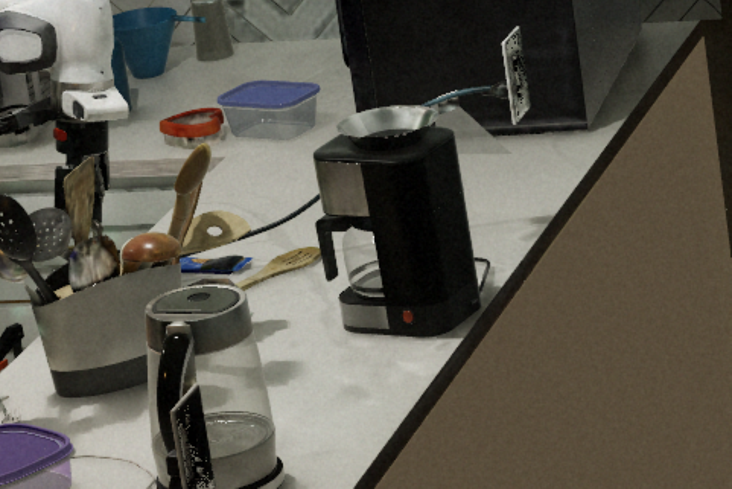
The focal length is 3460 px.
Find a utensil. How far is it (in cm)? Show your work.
Location: (101, 262)
Edge pixels: (68, 271), (117, 252)
Apparent size = √((117 − 68)² + (271 − 252)²) = 53 px
Physical size ≈ 6.9 cm
Depth = focal length × physical size / apparent size = 3460 × 6.9 / 53 = 450.5 cm
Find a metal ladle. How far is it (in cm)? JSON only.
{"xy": [0, 264], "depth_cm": 447.4}
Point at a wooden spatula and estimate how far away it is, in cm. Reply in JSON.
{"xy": [82, 215], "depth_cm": 449.7}
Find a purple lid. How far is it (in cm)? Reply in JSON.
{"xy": [26, 444], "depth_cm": 429.2}
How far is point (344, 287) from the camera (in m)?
4.836
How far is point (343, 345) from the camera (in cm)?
461.5
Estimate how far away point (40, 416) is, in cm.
452.9
